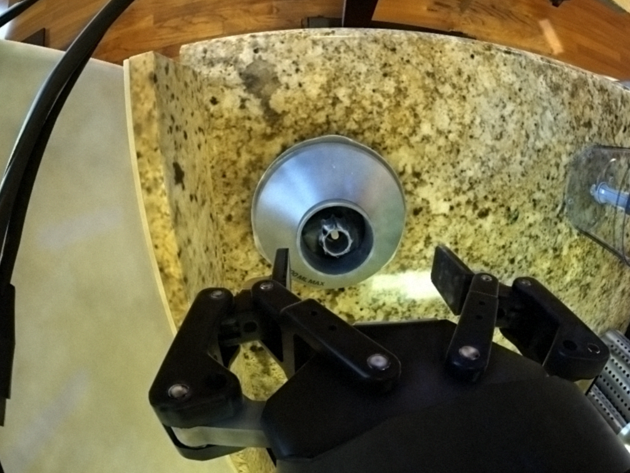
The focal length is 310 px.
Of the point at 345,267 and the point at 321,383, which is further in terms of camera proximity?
the point at 345,267

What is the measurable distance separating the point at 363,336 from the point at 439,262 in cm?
9.2

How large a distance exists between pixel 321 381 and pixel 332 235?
155mm

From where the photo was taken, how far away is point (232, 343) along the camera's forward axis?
4.37 inches

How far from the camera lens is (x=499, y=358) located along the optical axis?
7.5 centimetres

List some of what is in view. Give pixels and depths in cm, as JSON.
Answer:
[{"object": "grey cone", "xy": [332, 218], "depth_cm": 22.2}]

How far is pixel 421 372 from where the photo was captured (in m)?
0.074

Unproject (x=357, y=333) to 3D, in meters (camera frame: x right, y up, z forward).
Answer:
(0.012, -0.027, 0.081)

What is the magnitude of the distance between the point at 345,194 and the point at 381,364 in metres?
0.158

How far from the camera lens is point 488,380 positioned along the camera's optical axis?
2.64 inches

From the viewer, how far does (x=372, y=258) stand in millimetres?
241

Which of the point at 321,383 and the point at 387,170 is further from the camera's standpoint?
the point at 387,170

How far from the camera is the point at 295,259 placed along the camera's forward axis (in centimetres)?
23.7

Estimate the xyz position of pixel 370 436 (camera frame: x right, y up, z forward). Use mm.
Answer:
(8, -29, 38)

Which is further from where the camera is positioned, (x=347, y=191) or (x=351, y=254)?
(x=351, y=254)

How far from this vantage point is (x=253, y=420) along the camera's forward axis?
0.218 feet

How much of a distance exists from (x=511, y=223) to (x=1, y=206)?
1.274 feet

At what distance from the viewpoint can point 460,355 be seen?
0.070m
